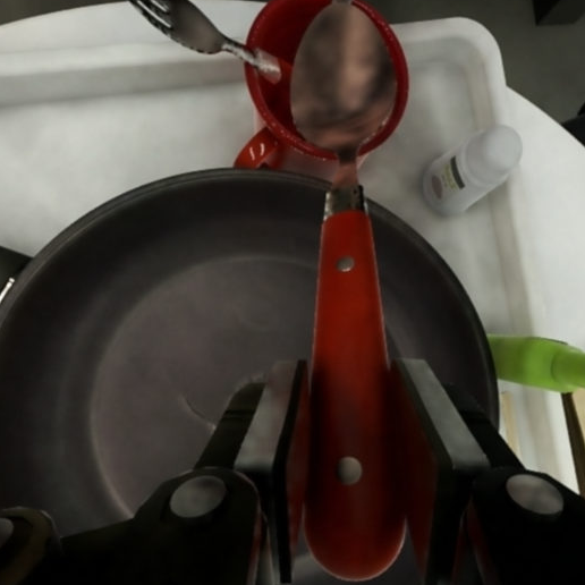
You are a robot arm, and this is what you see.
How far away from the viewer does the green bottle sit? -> 222 millimetres
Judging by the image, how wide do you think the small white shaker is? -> 38 millimetres
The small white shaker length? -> 76 millimetres
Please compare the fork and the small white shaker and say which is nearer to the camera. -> The fork
